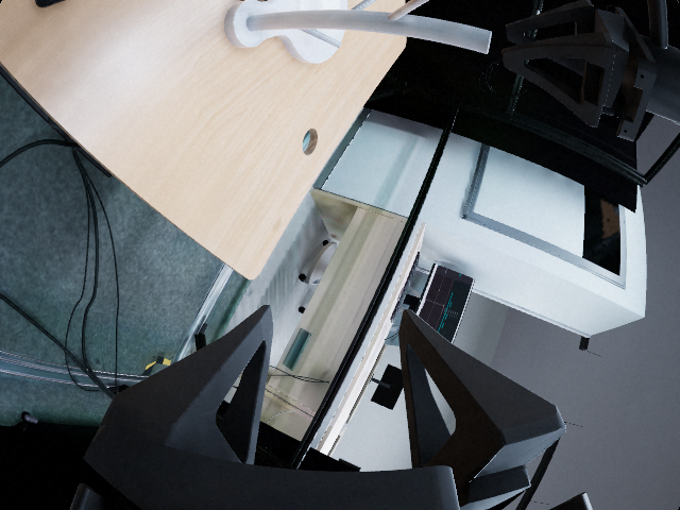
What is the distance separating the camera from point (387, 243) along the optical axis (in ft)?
5.131

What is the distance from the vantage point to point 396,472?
0.125ft

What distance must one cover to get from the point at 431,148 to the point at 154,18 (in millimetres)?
1870

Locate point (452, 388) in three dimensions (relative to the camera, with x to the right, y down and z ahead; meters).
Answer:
(0.029, 0.034, 0.065)

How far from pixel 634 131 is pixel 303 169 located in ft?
1.562

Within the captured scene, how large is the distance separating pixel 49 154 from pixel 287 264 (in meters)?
1.520

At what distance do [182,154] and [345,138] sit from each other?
182.1cm

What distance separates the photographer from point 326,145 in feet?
1.779

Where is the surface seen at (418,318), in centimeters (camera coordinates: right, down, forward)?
(2.9, 2.4, 10.5)

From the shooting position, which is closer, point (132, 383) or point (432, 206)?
point (132, 383)

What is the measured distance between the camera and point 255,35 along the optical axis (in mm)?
250

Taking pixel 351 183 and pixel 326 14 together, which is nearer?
pixel 326 14

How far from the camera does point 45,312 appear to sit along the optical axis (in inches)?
20.49

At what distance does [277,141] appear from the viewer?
40.3cm

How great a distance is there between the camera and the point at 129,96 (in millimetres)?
178

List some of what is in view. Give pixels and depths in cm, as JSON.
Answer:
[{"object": "white peg stand", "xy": [284, 20], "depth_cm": 21.5}]

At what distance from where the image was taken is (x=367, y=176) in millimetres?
1764

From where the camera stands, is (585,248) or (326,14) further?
(585,248)
